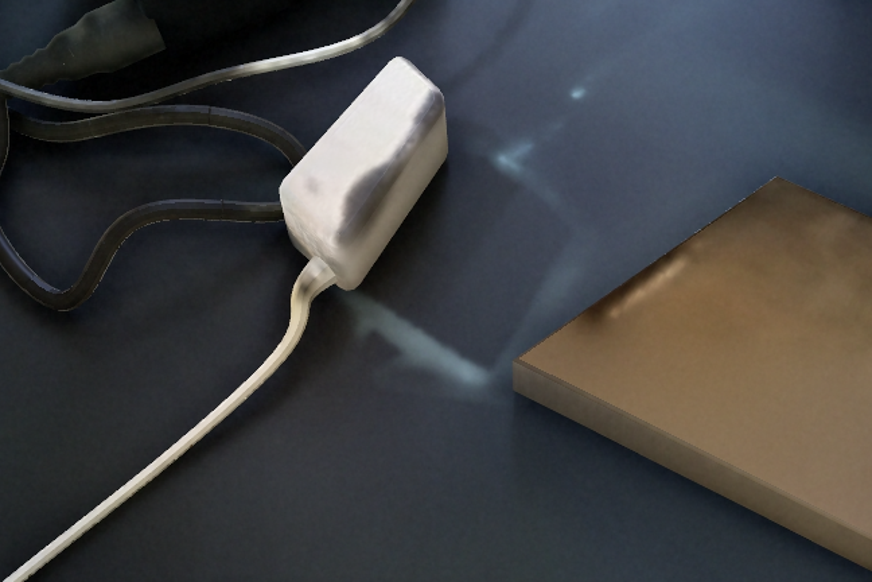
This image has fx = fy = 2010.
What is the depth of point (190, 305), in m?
0.589
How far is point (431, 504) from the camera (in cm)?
55.5
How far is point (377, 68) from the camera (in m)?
0.621
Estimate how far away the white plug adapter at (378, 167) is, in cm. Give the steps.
Real size: about 6.1 cm
Edge pixels: (302, 253), (443, 95)
Size in pixels = sqrt((443 - 302)^2 + (253 - 95)^2) = 212 px
Distance from the camera = focal length * real size / size in pixels = 2010 * 6.1 / 212 = 57.8 cm
